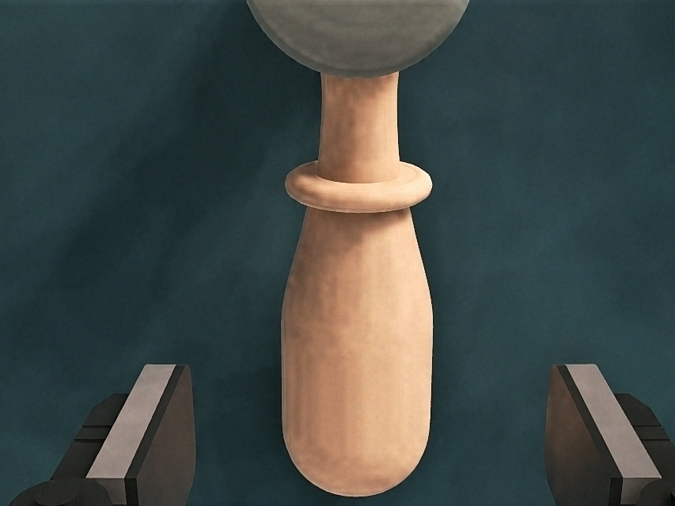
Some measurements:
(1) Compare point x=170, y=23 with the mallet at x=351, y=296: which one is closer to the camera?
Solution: the mallet at x=351, y=296
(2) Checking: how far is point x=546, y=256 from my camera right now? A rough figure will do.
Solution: approximately 20 centimetres
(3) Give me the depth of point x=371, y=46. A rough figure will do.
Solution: approximately 13 centimetres
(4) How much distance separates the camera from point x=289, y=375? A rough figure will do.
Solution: approximately 17 centimetres
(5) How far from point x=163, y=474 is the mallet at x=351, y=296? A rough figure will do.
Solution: approximately 5 centimetres
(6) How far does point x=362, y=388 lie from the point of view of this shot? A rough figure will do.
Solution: approximately 17 centimetres
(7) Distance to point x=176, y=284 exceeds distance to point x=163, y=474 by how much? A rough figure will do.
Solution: approximately 6 centimetres
